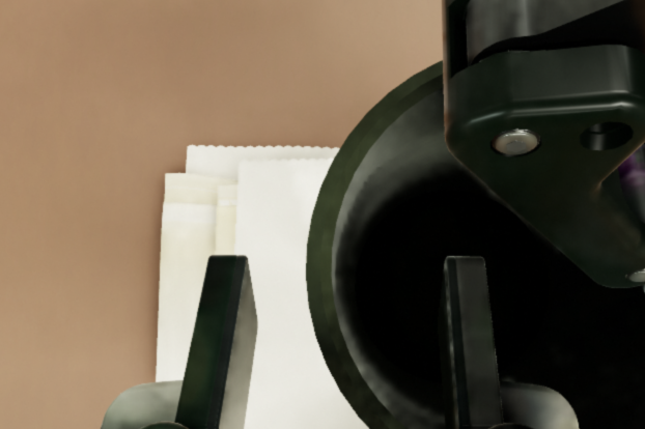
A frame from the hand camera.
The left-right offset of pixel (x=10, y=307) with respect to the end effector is 8 inches left.
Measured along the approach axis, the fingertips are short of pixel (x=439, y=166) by 4 inches.
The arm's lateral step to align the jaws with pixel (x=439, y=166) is 1 inch right.
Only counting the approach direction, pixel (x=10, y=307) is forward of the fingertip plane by 8 inches.
